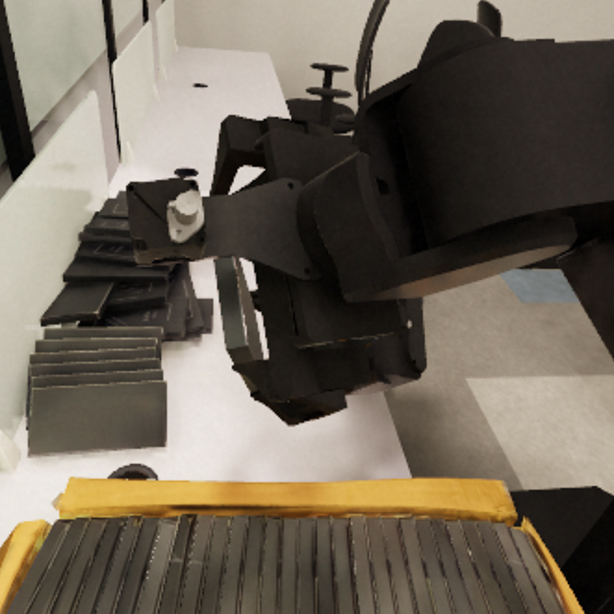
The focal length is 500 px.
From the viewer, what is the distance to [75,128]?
94.9 centimetres

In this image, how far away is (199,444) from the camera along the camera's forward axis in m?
0.74

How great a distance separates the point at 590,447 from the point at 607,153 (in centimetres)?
187.3

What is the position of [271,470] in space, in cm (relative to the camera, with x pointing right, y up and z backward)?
(-5.1, -22.9, -72.4)

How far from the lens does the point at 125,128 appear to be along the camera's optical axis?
57.65 inches

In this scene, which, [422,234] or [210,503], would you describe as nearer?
[422,234]

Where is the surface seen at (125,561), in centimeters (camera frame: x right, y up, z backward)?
(-14.6, -20.2, -41.0)

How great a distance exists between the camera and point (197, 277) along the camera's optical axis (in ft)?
3.53

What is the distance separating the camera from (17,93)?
2.554 feet

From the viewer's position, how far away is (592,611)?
104.7 centimetres

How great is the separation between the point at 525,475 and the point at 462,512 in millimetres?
1312

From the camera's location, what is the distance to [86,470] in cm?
69.2

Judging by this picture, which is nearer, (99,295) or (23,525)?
(23,525)

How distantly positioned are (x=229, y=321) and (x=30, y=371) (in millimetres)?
557

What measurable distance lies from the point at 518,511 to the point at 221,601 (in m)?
1.04

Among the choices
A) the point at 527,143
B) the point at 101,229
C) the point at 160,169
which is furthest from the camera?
the point at 160,169

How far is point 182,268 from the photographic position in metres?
0.99
